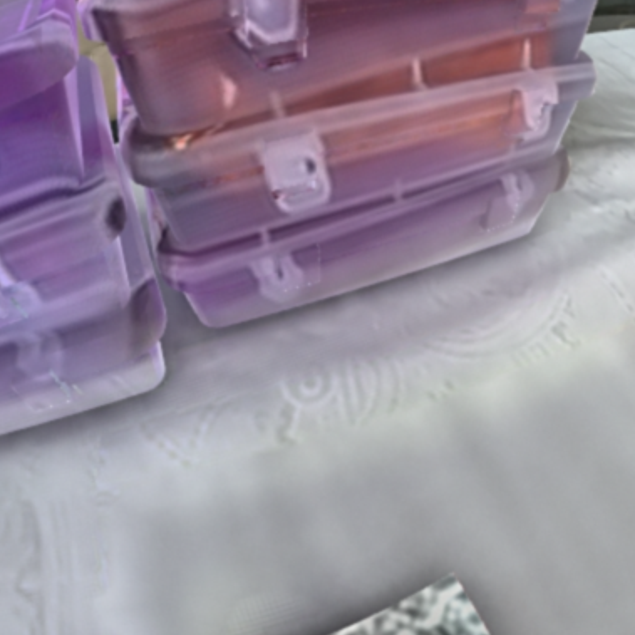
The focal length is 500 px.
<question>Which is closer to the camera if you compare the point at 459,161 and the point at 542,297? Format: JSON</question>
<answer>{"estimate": "point at 459,161"}</answer>
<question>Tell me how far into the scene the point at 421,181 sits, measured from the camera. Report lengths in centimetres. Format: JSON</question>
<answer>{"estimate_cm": 16.0}</answer>
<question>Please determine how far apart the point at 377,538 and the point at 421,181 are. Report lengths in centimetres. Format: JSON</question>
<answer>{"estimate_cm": 11.2}</answer>
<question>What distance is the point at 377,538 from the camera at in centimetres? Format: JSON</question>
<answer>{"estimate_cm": 13.6}</answer>
